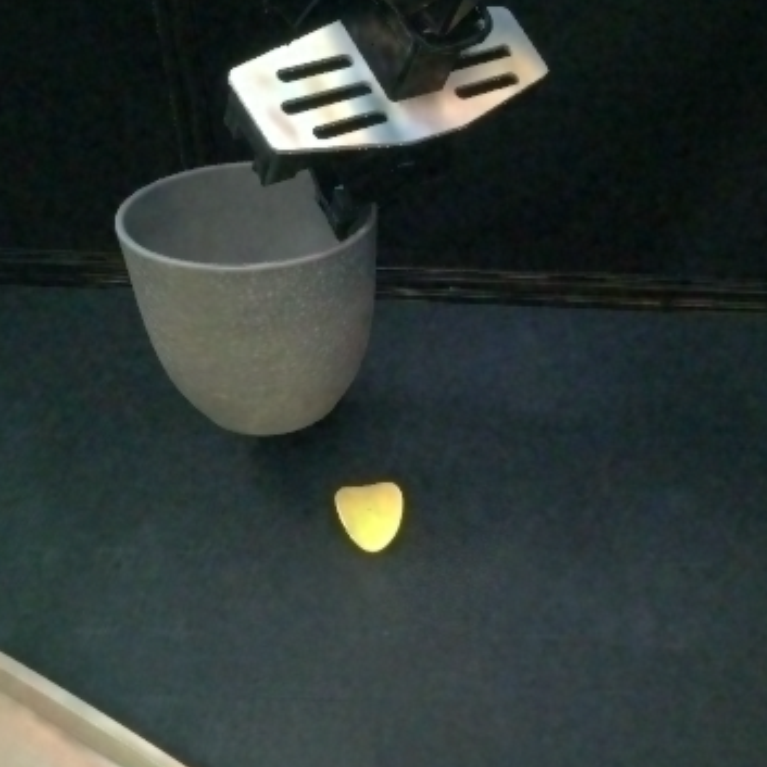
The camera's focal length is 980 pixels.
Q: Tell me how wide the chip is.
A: ~3.2 cm
